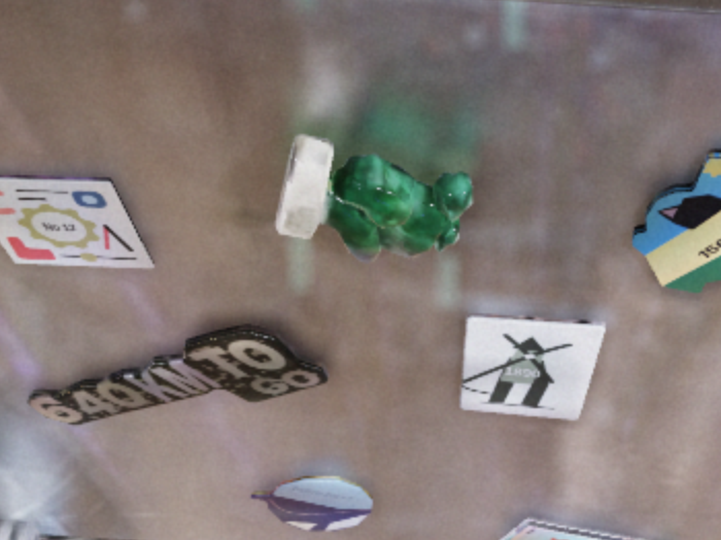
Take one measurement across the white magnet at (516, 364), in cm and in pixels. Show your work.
Physical size ≈ 5.3 cm
Edges: (463, 360), (592, 371)
Size in pixels = √((592 - 463)² + (371 - 360)²) = 129 px
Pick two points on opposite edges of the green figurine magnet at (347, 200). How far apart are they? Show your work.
Physical size ≈ 6.1 cm
Edges: (282, 185), (459, 228)
Size in pixels = √((459 - 282)² + (228 - 185)²) = 182 px
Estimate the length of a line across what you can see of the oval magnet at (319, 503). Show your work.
Physical size ≈ 5.9 cm
Edges: (268, 503), (372, 503)
Size in pixels = 372 - 268 = 104 px
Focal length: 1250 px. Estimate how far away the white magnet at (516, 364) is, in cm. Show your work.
Depth = focal length · physical size / size in pixels = 1250 · 5.3 / 129 = 51.4 cm
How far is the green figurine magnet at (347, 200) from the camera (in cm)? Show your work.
Depth = focal length · physical size / size in pixels = 1250 · 6.1 / 182 = 41.9 cm
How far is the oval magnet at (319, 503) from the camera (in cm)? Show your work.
Depth = focal length · physical size / size in pixels = 1250 · 5.9 / 104 = 70.9 cm
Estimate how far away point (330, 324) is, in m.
0.504
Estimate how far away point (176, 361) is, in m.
0.536
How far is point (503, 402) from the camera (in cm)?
55.2
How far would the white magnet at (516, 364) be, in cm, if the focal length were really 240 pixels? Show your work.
Depth = focal length · physical size / size in pixels = 240 · 5.3 / 129 = 9.9 cm
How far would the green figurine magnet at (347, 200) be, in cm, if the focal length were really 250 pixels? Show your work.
Depth = focal length · physical size / size in pixels = 250 · 6.1 / 182 = 8.4 cm
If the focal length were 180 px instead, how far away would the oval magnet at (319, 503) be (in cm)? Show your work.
Depth = focal length · physical size / size in pixels = 180 · 5.9 / 104 = 10.2 cm
